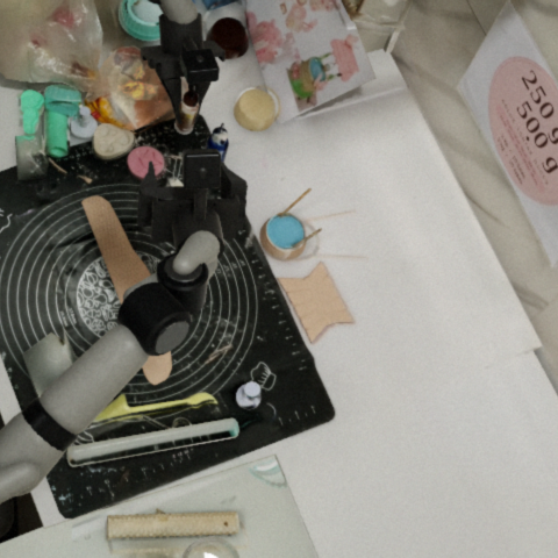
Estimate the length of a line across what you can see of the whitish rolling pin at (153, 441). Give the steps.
Physical span ≈ 22.7 cm
Opposite edges: (67, 457), (238, 426)
Span in pixels = √((238 − 67)² + (457 − 426)²) = 174 px
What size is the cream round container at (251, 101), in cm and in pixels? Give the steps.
Physical span ≈ 6.3 cm
Opposite edges: (254, 89), (254, 131)
Span in pixels = 131 − 89 = 42 px
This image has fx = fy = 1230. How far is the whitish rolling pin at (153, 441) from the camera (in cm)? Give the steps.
Distance from the camera = focal length × physical span ÷ span in pixels = 1230 × 22.7 ÷ 174 = 160.5 cm
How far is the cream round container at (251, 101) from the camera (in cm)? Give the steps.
Distance from the camera = focal length × physical span ÷ span in pixels = 1230 × 6.3 ÷ 42 = 184.5 cm
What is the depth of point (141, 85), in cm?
183.5
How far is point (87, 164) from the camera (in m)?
1.79
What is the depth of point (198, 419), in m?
1.68
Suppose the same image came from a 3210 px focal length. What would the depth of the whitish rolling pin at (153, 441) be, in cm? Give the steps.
Distance from the camera = focal length × physical span ÷ span in pixels = 3210 × 22.7 ÷ 174 = 418.8 cm
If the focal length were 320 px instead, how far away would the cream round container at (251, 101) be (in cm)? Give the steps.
Distance from the camera = focal length × physical span ÷ span in pixels = 320 × 6.3 ÷ 42 = 48.0 cm
